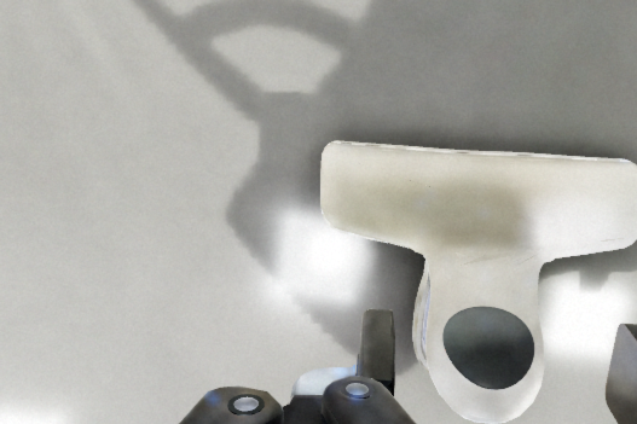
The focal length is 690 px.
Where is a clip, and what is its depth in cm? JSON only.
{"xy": [487, 259], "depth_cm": 18.1}
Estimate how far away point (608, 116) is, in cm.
19.3
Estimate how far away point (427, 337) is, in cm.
17.5
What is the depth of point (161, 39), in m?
0.185
